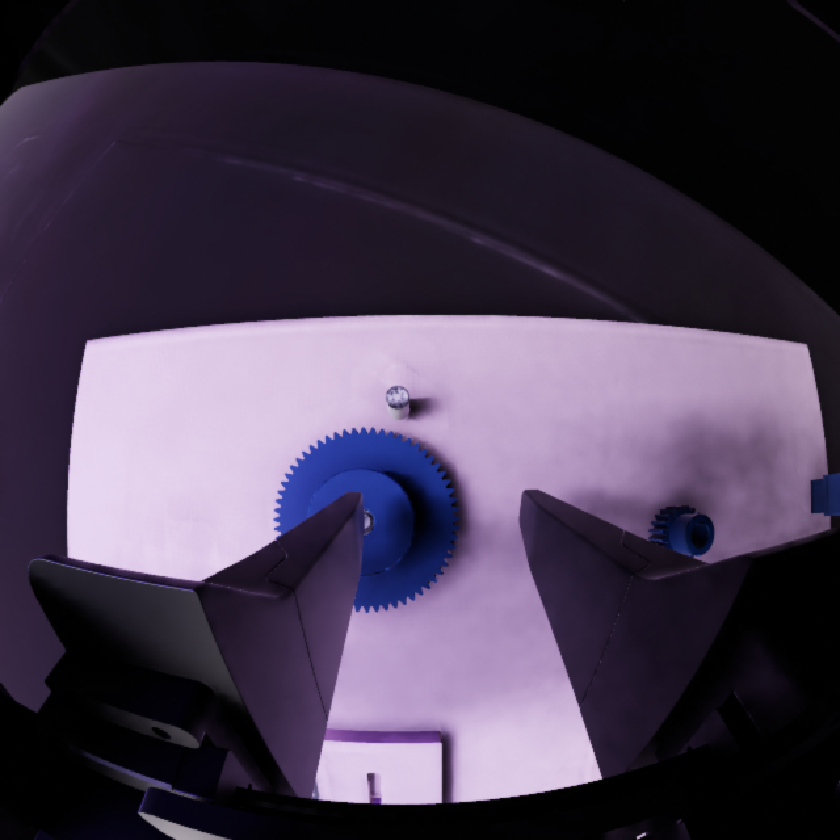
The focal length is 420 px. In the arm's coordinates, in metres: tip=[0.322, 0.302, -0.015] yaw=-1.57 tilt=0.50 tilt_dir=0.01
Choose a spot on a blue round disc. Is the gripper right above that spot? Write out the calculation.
Blue round disc: at (397, 502)
Spot straight below the gripper: (436, 509)
Error right in the image: about -0.013 m
Error up in the image: about 0.003 m
Image right, in the arm's axes = (cos(yaw), sin(yaw)) = (cos(-1.57), sin(-1.57)) = (0.001, -1.000)
Image up, in the arm's axes = (-sin(yaw), cos(yaw)) = (1.000, 0.001)
Move = error right * image right + error up * image up = -0.013 * (0.001, -1.000) + 0.003 * (1.000, 0.001) = (0.003, 0.013) m
New position = tip + move = (0.322, 0.302) + (0.003, 0.013) = (0.325, 0.315) m
Distance to move = sqrt(0.003^2 + 0.013^2) = 0.013 m
Lined up (within 0.02 m)? 0.013 < 0.02, so yes
